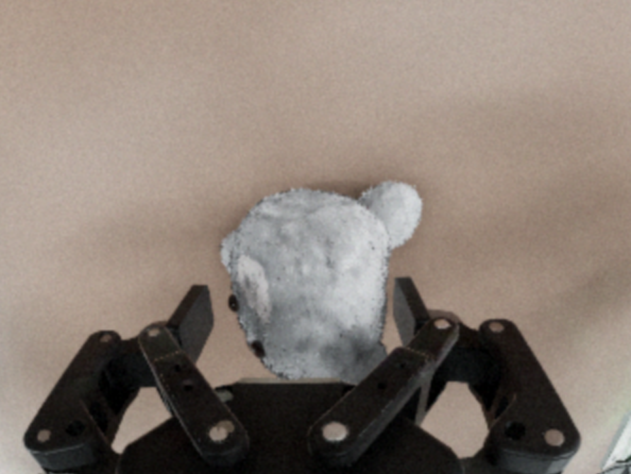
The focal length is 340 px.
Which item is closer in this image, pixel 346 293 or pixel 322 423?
pixel 322 423

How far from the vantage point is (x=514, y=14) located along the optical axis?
0.15 meters

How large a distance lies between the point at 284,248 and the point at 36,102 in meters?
0.21

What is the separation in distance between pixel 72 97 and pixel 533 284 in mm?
341

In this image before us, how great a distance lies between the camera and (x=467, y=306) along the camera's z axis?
0.21m

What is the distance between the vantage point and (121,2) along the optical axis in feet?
0.48

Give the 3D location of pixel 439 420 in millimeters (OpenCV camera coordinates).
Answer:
(109, 163, 257)

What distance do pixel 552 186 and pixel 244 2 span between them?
0.22 metres

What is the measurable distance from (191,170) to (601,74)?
0.915 feet

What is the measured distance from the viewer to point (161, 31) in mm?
156

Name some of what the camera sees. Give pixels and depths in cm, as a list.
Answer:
- grey plush toy (295, 301): 12.2 cm

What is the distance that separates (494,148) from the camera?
0.580 ft

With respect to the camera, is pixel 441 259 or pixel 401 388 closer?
pixel 401 388

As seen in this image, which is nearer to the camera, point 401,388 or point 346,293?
point 401,388

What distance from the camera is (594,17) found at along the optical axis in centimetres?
14.0

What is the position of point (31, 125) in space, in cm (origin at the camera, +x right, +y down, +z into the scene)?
(-20.3, -7.7, 17.3)

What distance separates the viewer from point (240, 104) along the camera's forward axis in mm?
172

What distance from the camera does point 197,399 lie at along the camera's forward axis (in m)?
0.07
